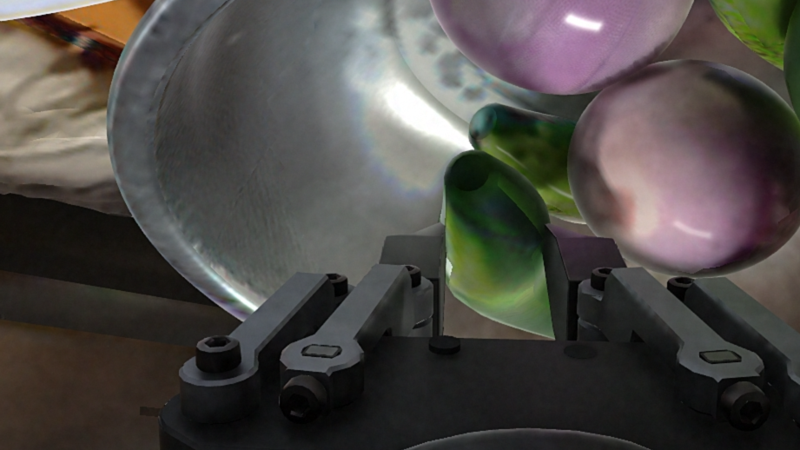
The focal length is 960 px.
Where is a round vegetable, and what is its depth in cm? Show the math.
Location: (679, 130)
Edge pixels: (679, 60), (755, 264)
Size in pixels = sqrt((755 - 679)^2 + (264 - 60)^2) = 218 px
Physical size ≈ 7.2 cm
Depth = focal length * physical size / size in pixels = 960 * 7.2 / 218 = 31.7 cm
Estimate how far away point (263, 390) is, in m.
0.128
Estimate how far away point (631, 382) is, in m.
0.133
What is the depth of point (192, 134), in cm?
29.7
